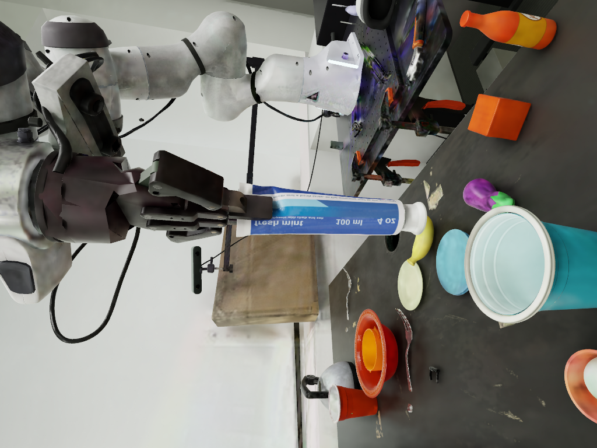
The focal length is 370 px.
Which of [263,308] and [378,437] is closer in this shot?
[378,437]

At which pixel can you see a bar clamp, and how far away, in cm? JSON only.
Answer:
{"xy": [396, 180], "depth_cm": 96.2}

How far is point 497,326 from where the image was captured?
480mm

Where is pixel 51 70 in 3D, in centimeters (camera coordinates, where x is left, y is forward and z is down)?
(18.9, 28.0, -11.7)

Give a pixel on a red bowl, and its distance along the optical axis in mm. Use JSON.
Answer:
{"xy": [390, 352], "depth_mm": 719}

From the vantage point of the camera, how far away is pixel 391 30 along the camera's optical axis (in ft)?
2.868

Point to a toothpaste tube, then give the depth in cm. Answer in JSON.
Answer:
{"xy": [380, 217], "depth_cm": 33.2}

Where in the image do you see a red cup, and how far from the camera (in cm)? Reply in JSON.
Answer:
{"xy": [358, 400], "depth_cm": 80.3}

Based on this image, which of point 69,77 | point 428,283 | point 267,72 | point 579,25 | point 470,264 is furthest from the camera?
point 267,72

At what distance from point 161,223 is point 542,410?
448 mm

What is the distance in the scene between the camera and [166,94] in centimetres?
81.7

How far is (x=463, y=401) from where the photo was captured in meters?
0.533

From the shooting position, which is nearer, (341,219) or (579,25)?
(341,219)

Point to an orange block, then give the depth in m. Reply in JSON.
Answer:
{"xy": [495, 122], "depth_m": 0.455}

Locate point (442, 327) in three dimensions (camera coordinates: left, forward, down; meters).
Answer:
(-0.236, 0.600, 0.170)

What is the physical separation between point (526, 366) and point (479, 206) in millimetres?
201

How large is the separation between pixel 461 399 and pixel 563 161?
0.358 metres

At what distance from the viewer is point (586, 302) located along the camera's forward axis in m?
0.300

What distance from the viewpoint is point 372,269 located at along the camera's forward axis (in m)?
0.911

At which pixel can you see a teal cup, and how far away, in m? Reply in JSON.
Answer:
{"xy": [558, 259], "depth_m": 0.278}

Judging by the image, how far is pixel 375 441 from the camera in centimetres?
81.6

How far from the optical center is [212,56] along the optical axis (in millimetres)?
817

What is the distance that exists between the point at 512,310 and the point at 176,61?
78.0cm
